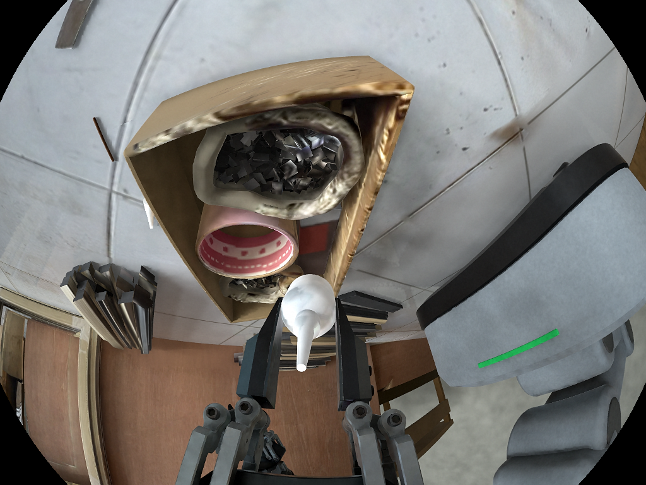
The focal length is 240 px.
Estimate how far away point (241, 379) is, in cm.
8.4
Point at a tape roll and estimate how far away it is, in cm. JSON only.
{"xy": [209, 244], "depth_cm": 20.5}
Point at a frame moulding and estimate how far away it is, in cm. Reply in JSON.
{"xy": [365, 318], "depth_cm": 52.6}
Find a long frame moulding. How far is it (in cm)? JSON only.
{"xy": [144, 339], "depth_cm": 34.3}
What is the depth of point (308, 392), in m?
0.709
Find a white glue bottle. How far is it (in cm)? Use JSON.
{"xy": [307, 297], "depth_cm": 11.4}
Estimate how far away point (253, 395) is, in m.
0.078
